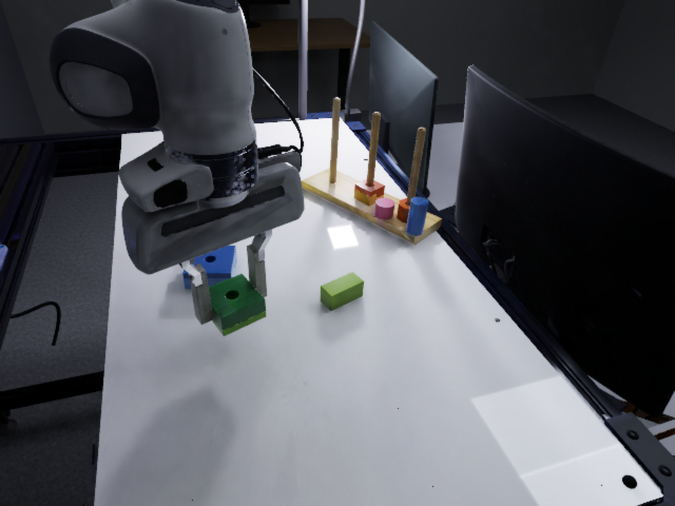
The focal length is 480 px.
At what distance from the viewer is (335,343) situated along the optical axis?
646mm

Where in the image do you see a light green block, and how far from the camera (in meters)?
(348, 289), 0.692 meters

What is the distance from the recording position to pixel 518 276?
876 mm

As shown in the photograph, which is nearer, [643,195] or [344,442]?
[344,442]

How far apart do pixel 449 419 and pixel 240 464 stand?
0.782 ft

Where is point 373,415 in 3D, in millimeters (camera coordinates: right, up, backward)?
(42, -188, -558)

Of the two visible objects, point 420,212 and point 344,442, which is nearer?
point 344,442

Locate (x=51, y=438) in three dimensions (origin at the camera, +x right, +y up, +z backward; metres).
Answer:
(-0.938, -0.606, -1.586)

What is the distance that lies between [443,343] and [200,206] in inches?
14.50

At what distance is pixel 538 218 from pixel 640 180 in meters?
0.184

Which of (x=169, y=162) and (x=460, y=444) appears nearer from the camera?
(x=169, y=162)

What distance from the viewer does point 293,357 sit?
2.042ft

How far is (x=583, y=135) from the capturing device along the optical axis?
70.5cm

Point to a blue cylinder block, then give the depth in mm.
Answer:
(422, 202), 797 mm

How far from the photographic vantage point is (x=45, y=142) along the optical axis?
1.114 metres

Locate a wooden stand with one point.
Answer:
(323,188)

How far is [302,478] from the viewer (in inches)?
19.49

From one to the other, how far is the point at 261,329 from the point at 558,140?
20.85 inches

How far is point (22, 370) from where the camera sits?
5.900ft

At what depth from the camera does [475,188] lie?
0.981m

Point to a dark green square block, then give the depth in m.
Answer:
(237, 307), 0.580 m
